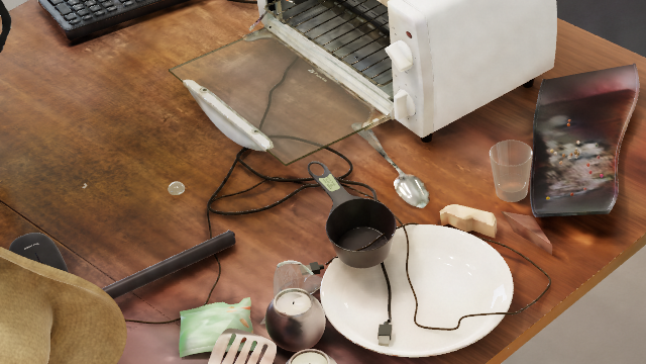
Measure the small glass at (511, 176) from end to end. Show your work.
True span ≈ 7.7 cm
Edge pixels: (511, 139), (511, 201)
Span in the image = 201 − 139 = 62 px
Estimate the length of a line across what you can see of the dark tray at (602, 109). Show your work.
True span ≈ 11.1 cm
Edge pixels: (533, 137), (621, 141)
Span in the image = √((621 − 533)² + (141 − 137)²) = 88 px
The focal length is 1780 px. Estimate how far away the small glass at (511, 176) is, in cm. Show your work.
Distance from the camera = focal length × true span / span in the image = 1780 × 7.7 / 62 = 221.1 cm
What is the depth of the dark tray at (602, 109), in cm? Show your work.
Distance from the camera = focal length × true span / span in the image = 1780 × 11.1 / 88 = 224.5 cm
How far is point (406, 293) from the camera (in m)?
2.073
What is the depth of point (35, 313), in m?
1.915
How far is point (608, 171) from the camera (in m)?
2.206
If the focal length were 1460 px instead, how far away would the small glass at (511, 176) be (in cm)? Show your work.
Distance from the camera = focal length × true span / span in the image = 1460 × 7.7 / 62 = 181.3 cm
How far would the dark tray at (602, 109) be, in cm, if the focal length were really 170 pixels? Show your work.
Distance from the camera = focal length × true span / span in the image = 170 × 11.1 / 88 = 21.4 cm
